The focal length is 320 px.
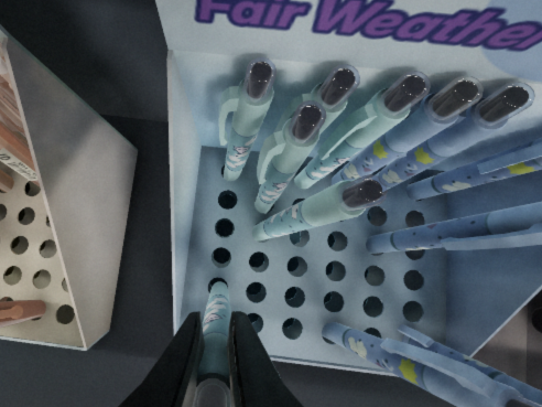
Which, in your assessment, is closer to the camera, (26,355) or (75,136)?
(75,136)

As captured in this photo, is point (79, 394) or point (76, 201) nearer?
point (76, 201)

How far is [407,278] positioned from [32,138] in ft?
0.71

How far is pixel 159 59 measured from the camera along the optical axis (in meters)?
0.14

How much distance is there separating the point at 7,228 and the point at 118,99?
106mm

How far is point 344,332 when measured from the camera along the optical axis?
17.3 centimetres

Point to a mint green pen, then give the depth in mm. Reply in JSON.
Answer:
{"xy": [365, 128], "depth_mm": 110}

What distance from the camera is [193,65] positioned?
0.09 metres

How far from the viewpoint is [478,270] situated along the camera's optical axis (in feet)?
0.59

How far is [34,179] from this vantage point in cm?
13.3

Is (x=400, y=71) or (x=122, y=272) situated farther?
(x=122, y=272)

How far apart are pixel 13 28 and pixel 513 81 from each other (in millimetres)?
187

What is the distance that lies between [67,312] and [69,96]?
0.465 ft

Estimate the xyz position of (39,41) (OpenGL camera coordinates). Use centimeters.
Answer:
(-11.1, 7.7, -12.8)

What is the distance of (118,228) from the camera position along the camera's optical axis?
193 mm

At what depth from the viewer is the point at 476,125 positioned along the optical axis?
0.346 ft

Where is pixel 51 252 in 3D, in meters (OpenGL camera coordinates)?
(-0.145, -0.032, -0.186)

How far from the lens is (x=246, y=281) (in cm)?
18.5
